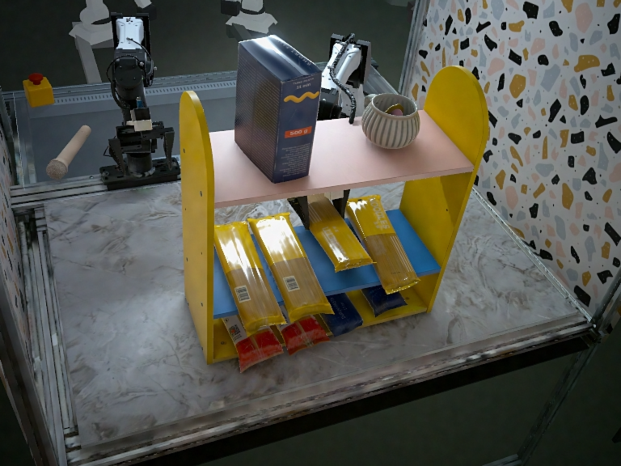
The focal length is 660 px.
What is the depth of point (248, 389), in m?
1.270
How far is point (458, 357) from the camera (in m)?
1.408
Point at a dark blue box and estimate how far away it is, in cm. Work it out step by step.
Pixel: (267, 133)
Endpoints: (272, 182), (281, 39)
Size in pixels = √((281 − 272)² + (182 − 39)²) = 143 px
Real size ≈ 23.0 cm
Distance from the camera = focal length × real size ÷ size in pixels = 660 × 23.0 ÷ 143 = 106.2 cm
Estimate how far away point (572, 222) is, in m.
1.587
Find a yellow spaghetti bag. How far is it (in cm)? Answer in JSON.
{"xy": [351, 252], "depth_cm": 130.2}
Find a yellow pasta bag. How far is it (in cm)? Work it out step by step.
Pixel: (296, 274)
Endpoints: (271, 274), (307, 258)
Size in pixels = √((307 − 271)² + (274 − 258)²) = 39 px
Real size ≈ 8.0 cm
Distance from the camera = focal length × real size ÷ size in pixels = 660 × 8.0 ÷ 39 = 135.4 cm
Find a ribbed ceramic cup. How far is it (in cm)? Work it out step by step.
Pixel: (400, 128)
Endpoints: (361, 120), (420, 120)
Size in pixels = 420 − 361 = 59 px
Real size ≈ 10.6 cm
Distance from the camera = focal length × real size ÷ size in pixels = 660 × 10.6 ÷ 59 = 118.6 cm
